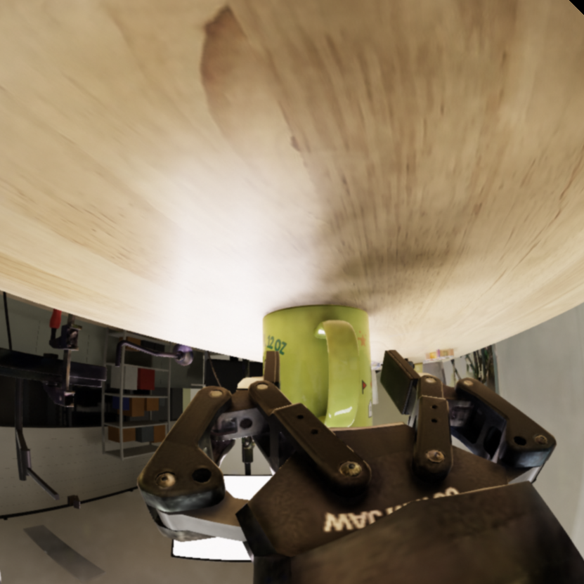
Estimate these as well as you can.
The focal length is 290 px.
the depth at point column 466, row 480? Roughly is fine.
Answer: 6 cm
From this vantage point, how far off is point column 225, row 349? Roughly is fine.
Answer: 42 cm
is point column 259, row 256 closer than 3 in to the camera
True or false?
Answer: false
